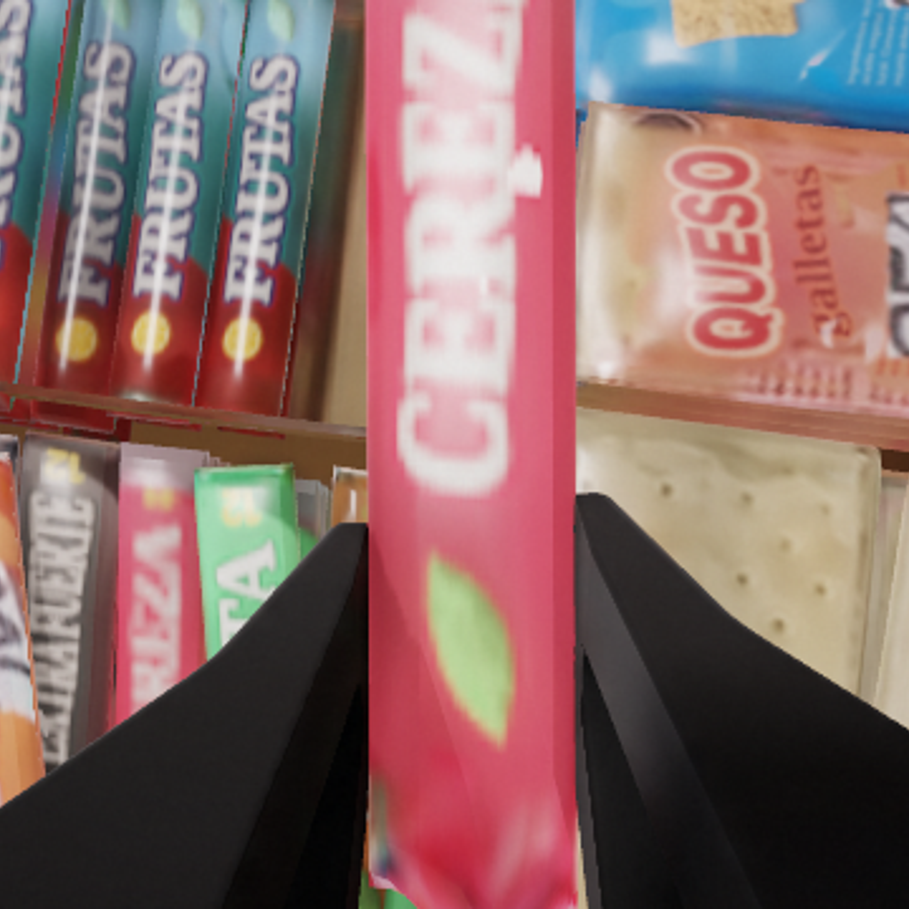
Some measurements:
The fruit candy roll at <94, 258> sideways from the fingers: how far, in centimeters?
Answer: Estimate: 7.5 centimeters left.
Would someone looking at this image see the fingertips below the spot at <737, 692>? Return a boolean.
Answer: False.
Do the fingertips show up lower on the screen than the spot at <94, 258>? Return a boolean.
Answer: True.
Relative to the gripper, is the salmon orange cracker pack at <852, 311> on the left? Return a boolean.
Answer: false
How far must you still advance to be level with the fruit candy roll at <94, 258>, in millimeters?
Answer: Roughly 164 millimeters ahead of the tips.
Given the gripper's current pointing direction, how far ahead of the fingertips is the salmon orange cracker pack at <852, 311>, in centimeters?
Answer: I'd say 13.6 centimeters.
